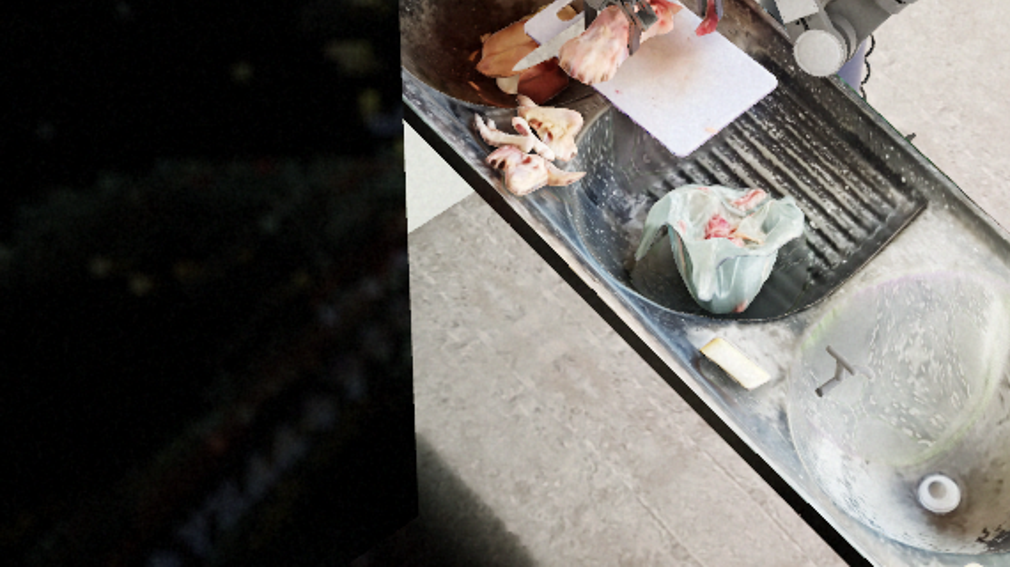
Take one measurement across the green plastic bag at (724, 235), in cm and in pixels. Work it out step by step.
Real size ~ 17.9 cm
Opposite edges: (668, 194), (770, 269)
Apparent size = sqrt((770 - 668)**2 + (269 - 194)**2) = 127 px
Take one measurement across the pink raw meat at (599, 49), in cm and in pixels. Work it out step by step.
Real size ~ 7.5 cm
Opposite edges: (584, 31), (618, 70)
Apparent size = sqrt((618 - 584)**2 + (70 - 31)**2) = 52 px
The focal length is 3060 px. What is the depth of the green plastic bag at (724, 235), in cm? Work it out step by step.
Distance = focal length * real size / apparent size = 3060 * 17.9 / 127 = 431.3 cm
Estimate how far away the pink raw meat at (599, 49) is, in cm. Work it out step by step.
Distance = focal length * real size / apparent size = 3060 * 7.5 / 52 = 441.3 cm
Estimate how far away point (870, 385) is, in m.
4.28
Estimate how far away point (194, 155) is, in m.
3.87
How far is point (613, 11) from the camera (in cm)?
442.1
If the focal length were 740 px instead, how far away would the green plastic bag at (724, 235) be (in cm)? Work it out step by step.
Distance = focal length * real size / apparent size = 740 * 17.9 / 127 = 104.3 cm
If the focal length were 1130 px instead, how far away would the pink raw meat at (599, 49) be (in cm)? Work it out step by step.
Distance = focal length * real size / apparent size = 1130 * 7.5 / 52 = 163.0 cm
